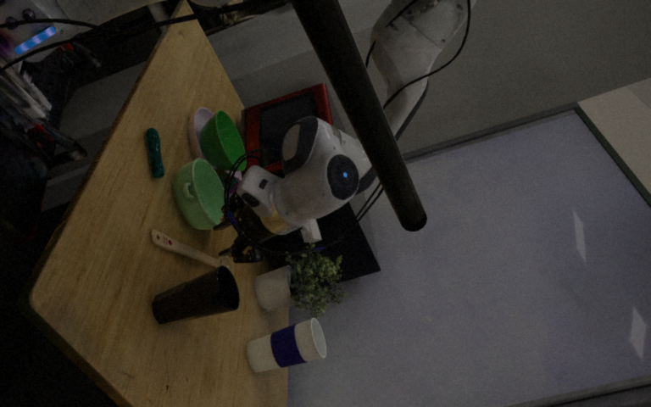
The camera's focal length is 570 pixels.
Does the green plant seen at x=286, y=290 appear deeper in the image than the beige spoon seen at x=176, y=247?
yes
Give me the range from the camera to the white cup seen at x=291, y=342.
122.1 cm
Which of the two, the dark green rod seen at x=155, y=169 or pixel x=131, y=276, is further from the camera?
the dark green rod seen at x=155, y=169
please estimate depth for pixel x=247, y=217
101.4 cm
